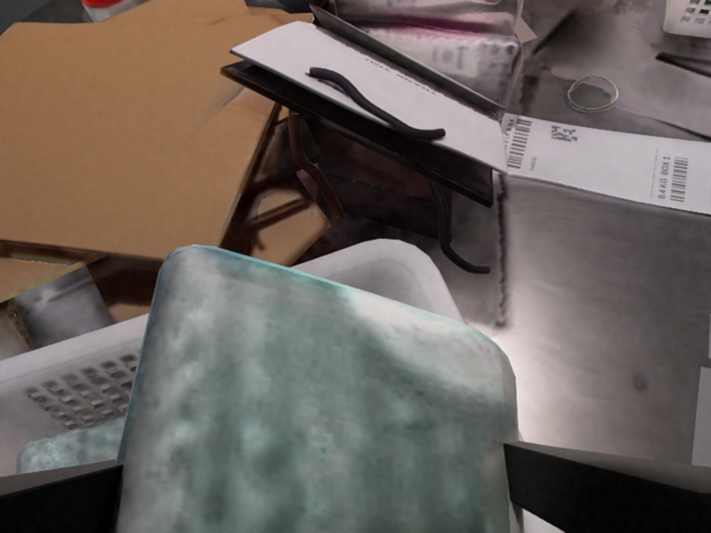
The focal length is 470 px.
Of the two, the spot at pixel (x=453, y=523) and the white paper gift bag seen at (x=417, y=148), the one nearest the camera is the spot at pixel (x=453, y=523).
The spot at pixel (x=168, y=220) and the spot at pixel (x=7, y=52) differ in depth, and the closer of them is the spot at pixel (x=168, y=220).
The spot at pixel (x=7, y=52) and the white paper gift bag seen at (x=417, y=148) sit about 15.3 inches from each other.
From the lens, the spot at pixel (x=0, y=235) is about 11.4 inches away.
